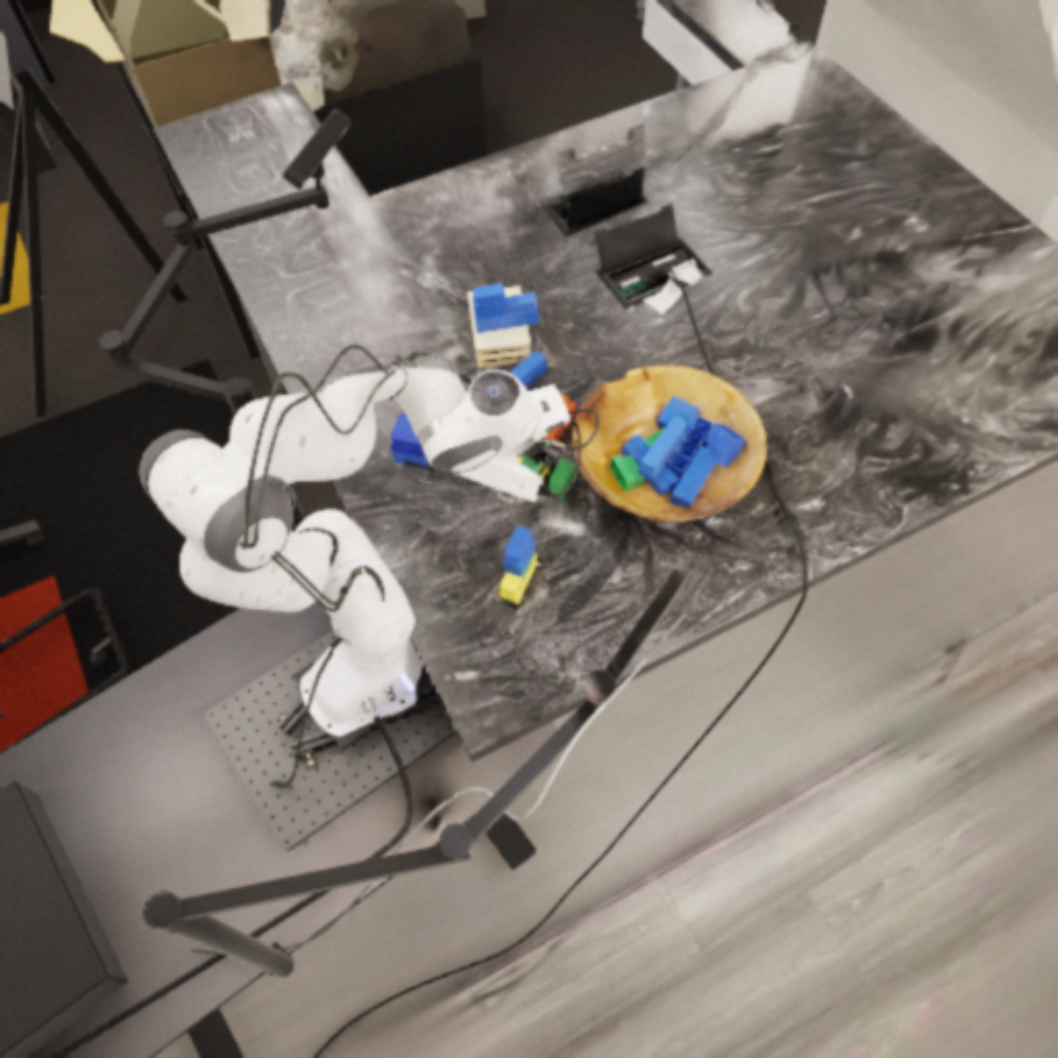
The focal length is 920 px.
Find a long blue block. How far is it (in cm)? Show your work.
Pixel: (660, 457)
Endpoints: (642, 476), (683, 420)
Apparent size = sqrt((683 - 642)**2 + (476 - 420)**2) = 69 px
True size ~ 13.5 cm
Distance = focal length * true size / apparent size = 920 * 13.5 / 69 = 180.0 cm
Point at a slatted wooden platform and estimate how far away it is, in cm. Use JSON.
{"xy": [511, 341], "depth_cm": 185.0}
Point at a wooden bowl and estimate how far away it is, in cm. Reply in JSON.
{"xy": [623, 401], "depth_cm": 178.1}
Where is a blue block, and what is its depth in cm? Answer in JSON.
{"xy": [707, 463], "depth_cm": 171.8}
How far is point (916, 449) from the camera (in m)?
1.768
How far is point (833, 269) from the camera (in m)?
2.023
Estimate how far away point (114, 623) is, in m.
2.691
